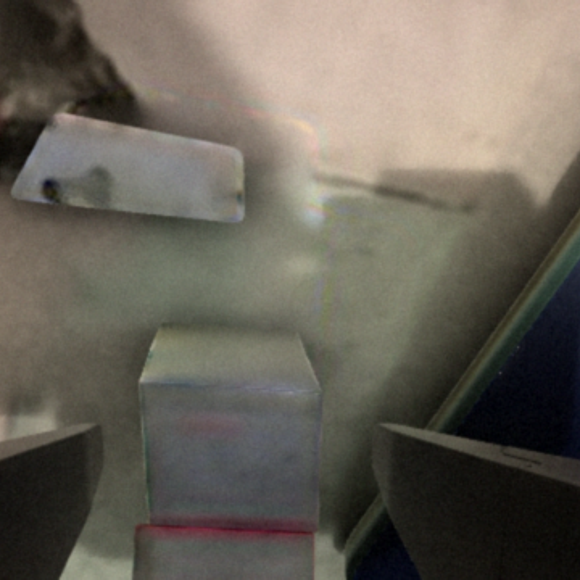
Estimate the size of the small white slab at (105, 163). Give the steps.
Real size ≈ 4.8 cm
Edges: (29, 155), (243, 178)
Size in the image = √((243 - 29)² + (178 - 155)²) = 215 px
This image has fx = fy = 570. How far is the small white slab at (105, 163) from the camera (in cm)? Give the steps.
Distance from the camera = focal length · real size / size in the image = 570 · 4.8 / 215 = 12.7 cm
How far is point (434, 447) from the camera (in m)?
0.097
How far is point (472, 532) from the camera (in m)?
0.086
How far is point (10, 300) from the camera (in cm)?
15.5
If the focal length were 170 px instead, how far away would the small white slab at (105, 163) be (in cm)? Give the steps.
Distance from the camera = focal length · real size / size in the image = 170 · 4.8 / 215 = 3.8 cm
